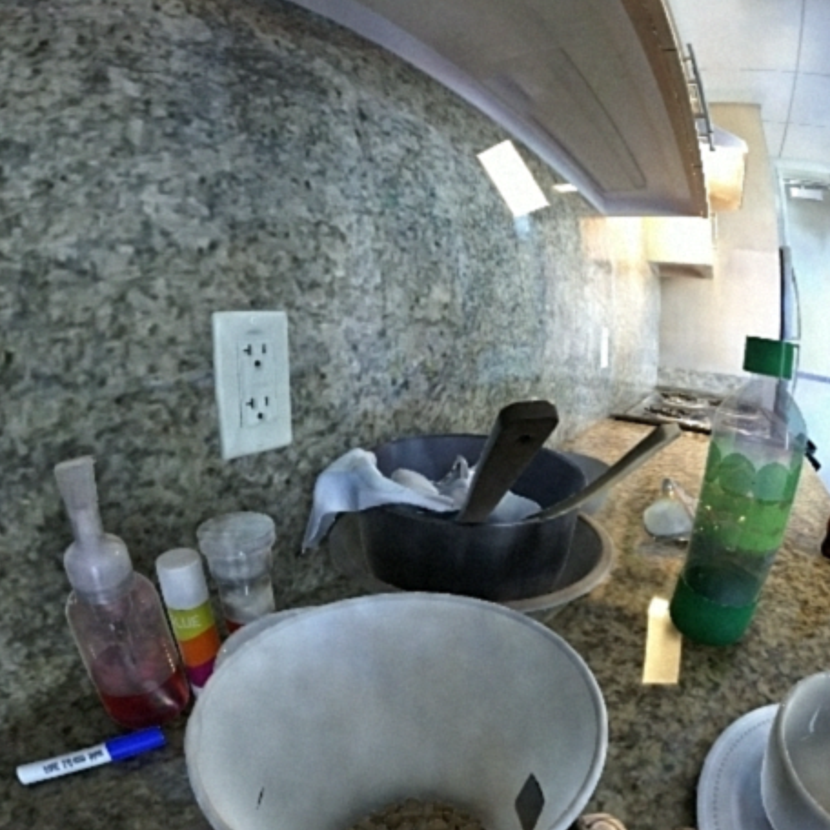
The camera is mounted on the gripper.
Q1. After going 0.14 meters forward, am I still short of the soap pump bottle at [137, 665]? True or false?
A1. false

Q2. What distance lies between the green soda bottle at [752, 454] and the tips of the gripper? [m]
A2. 0.301 meters

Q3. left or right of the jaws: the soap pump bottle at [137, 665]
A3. left

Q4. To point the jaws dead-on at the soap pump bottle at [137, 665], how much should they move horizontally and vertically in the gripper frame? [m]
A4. 0.152 meters to the left, 0.034 meters down

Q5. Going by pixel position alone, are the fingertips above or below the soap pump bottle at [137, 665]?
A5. below

